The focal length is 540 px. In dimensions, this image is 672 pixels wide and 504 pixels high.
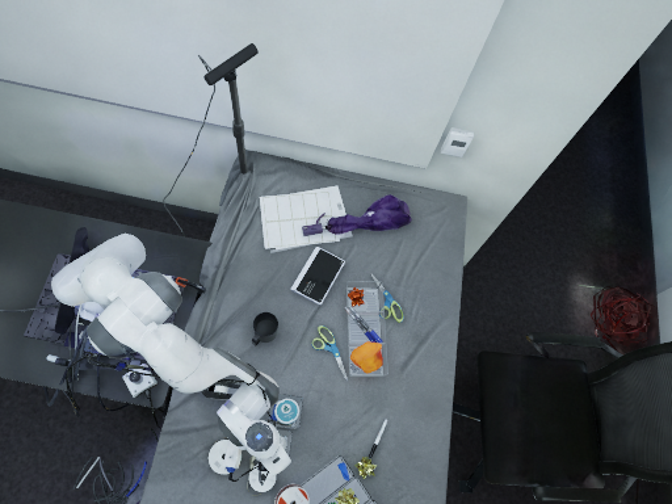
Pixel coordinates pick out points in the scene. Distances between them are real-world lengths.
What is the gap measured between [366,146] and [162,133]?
827 millimetres

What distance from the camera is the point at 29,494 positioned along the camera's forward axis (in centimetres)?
221.7

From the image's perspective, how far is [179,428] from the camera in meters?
1.703

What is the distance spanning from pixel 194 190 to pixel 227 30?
41.84 inches

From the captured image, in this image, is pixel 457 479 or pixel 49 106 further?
pixel 457 479

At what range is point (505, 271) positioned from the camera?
9.330 feet

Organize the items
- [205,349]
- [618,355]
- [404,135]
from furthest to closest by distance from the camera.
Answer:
1. [618,355]
2. [404,135]
3. [205,349]

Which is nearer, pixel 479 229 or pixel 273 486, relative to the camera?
pixel 273 486

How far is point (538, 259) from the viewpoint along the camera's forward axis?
289.1cm

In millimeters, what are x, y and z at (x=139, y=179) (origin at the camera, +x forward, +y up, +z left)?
(2521, 341, 918)

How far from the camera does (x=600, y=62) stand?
145.3 cm

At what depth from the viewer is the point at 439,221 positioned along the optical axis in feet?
6.878

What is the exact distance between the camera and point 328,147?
2023 millimetres

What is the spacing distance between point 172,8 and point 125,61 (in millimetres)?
339

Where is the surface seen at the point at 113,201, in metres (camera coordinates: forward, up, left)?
(2.778, 0.260, 1.146)

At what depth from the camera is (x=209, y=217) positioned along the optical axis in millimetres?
2745

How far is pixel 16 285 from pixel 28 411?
81.2 cm

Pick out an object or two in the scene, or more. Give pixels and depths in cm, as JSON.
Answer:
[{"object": "chair", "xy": [524, 428], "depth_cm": 206.7}, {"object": "black white box", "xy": [327, 269], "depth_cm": 195.0}, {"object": "clear case", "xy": [370, 297], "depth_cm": 193.9}, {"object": "white label sheets", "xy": [288, 215], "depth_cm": 203.5}, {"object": "purple umbrella", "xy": [383, 219], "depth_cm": 200.1}]
